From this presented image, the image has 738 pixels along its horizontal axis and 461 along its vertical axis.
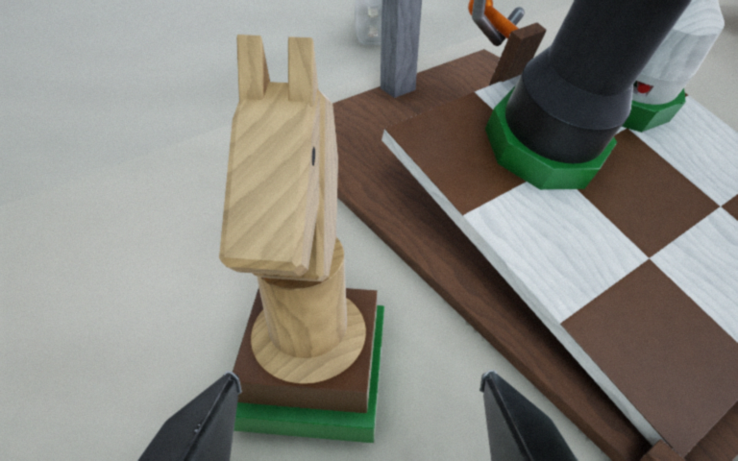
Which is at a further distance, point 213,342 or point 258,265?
point 213,342

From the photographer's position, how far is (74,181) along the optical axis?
0.846ft

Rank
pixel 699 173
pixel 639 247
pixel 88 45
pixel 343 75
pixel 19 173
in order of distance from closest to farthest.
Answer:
pixel 639 247
pixel 699 173
pixel 19 173
pixel 343 75
pixel 88 45

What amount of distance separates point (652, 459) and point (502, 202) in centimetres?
9.2

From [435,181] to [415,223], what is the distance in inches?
1.51

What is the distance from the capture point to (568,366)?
17.7cm

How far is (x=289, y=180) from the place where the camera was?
0.329 ft

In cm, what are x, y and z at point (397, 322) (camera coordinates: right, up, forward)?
(1.1, -3.5, 19.9)

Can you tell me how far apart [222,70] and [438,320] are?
231mm

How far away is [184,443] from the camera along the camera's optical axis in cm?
7.8

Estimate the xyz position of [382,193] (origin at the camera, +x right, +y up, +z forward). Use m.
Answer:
(0.006, 0.017, 0.242)

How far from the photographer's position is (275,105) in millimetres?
104

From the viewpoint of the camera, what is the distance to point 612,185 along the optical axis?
20.5cm

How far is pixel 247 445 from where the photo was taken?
165 millimetres

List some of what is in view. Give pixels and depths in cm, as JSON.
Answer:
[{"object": "rook", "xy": [609, 44], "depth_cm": 15.7}, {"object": "hook", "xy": [498, 38], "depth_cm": 23.1}, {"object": "knight", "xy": [305, 263], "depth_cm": 10.4}]

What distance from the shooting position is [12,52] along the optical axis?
1.171 feet

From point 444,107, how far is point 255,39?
12.7 centimetres

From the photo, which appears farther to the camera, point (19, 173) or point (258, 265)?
point (19, 173)
